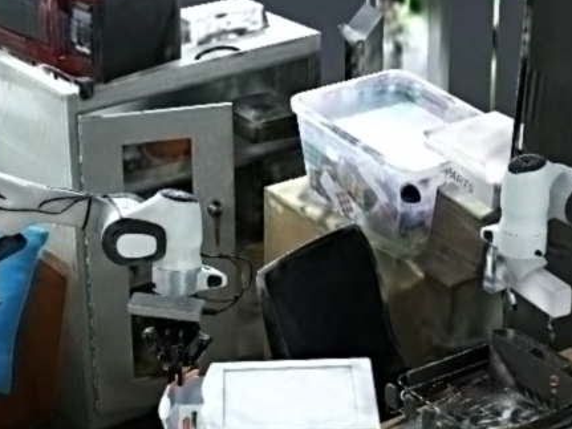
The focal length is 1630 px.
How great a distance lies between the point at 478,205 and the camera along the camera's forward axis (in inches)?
159.24

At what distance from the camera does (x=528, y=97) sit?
12.673 feet

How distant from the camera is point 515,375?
360.7 centimetres

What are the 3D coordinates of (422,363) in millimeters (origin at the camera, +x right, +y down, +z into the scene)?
(351, 382, 4178)

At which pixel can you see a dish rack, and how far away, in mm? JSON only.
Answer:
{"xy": [490, 427], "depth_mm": 3519}

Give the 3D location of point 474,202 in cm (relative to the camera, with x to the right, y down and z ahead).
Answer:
(47.0, -3.0, 405.4)

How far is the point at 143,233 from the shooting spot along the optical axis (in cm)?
282.9

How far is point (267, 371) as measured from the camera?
3194mm

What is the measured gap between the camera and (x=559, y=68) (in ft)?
12.307

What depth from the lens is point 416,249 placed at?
4209 millimetres

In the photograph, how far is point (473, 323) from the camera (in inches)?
161.57
